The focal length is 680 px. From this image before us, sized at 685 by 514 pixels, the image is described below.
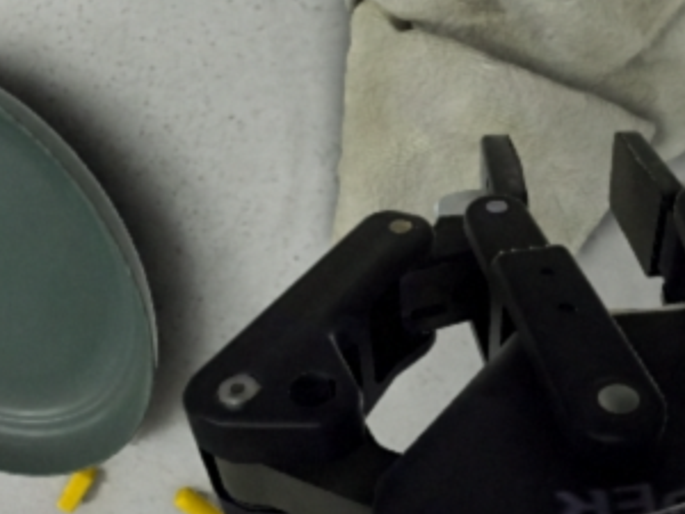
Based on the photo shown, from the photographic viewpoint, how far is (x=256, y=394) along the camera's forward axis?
87 millimetres

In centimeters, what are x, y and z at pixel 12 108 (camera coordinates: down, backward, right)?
(-5.5, -24.9, -13.4)

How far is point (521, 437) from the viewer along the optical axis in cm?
7.9

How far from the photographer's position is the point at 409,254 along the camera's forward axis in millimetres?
115

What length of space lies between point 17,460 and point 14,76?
22.9 centimetres

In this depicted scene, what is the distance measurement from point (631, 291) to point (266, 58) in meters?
0.204

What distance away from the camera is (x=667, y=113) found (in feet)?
0.851

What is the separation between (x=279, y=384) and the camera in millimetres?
88

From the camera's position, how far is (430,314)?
12.6 cm

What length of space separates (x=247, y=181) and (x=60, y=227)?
0.320 feet

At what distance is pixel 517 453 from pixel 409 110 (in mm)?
200

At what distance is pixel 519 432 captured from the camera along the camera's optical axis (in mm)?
80

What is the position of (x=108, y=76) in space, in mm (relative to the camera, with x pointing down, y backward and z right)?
(-74, -273, -102)

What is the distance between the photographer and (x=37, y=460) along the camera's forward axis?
369 mm

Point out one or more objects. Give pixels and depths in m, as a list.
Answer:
- plate (28, 311): 0.337 m
